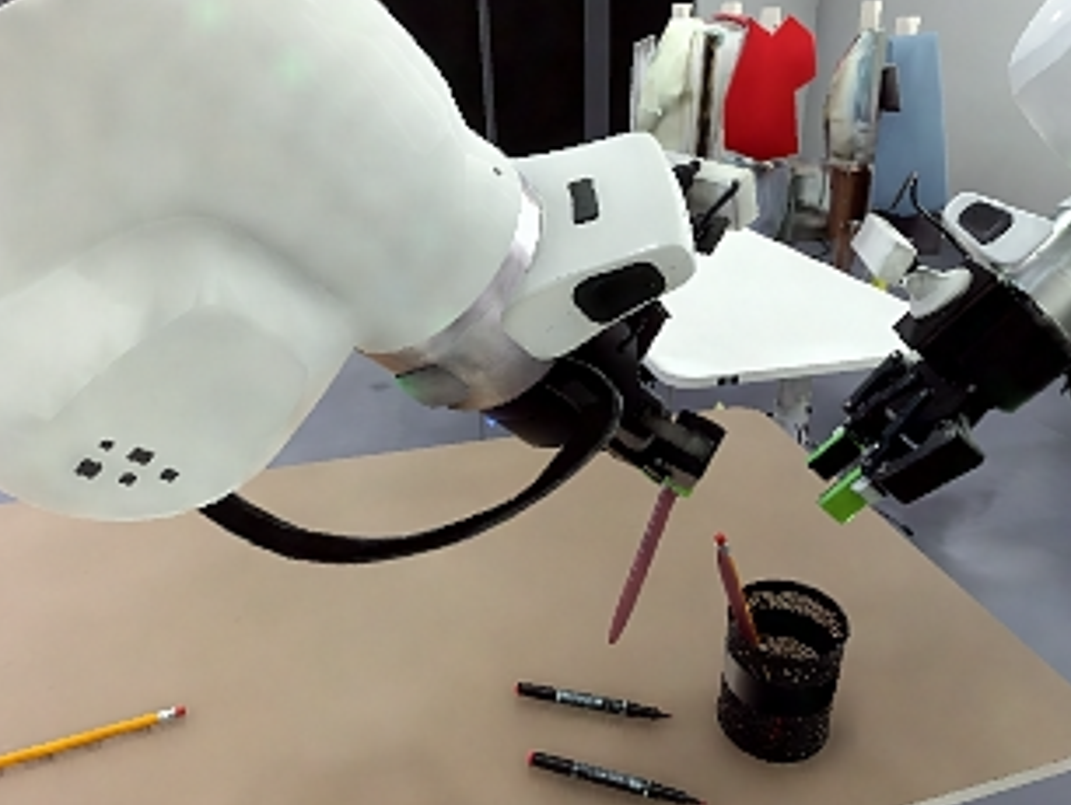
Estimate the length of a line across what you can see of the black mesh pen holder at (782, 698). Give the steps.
True size ≈ 12.7 cm
Edges: (772, 762), (793, 581)
Size in the image = √((793 - 772)² + (762 - 581)²) = 182 px
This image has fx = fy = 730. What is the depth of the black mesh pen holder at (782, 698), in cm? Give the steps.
Depth = focal length · true size / size in the image = 730 · 12.7 / 182 = 50.9 cm
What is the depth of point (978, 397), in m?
0.45
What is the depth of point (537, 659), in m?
0.60
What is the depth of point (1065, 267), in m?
0.42
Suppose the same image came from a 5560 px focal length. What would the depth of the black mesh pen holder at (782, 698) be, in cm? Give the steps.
Depth = focal length · true size / size in the image = 5560 · 12.7 / 182 = 388.0 cm
